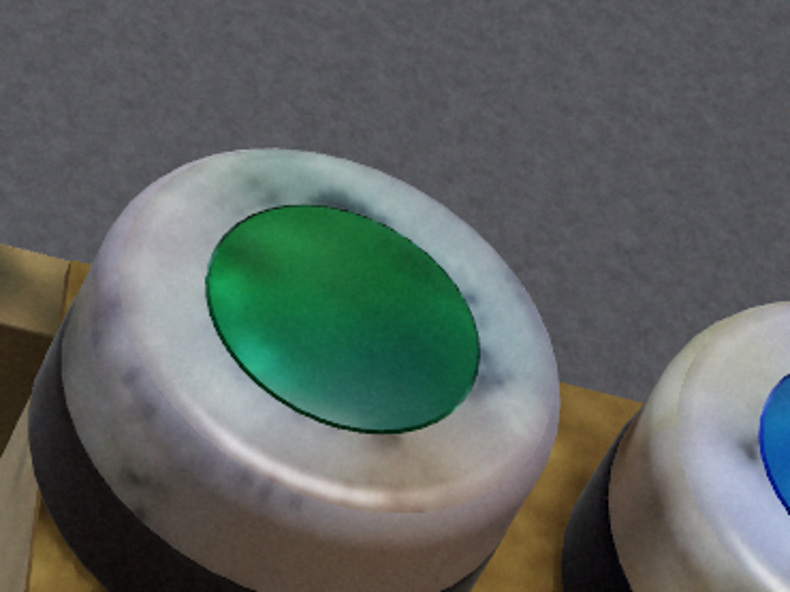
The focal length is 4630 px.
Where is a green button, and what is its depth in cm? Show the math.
Location: (406, 516)
Endpoints: (38, 369), (557, 369)
Size in pixels = 557 − 38 = 519 px
Actual size ≈ 7.3 cm
Depth = focal length × actual size ÷ size in pixels = 4630 × 7.3 ÷ 519 = 65.1 cm
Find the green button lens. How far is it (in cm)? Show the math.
Location: (336, 355)
Endpoints: (215, 256), (469, 384)
Size in pixels = √((469 − 215)² + (384 − 256)²) = 284 px
Actual size ≈ 3.9 cm
Depth = focal length × actual size ÷ size in pixels = 4630 × 3.9 ÷ 284 = 63.6 cm
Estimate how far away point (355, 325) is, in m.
0.64
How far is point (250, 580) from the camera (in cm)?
63.1
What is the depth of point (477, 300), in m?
0.65
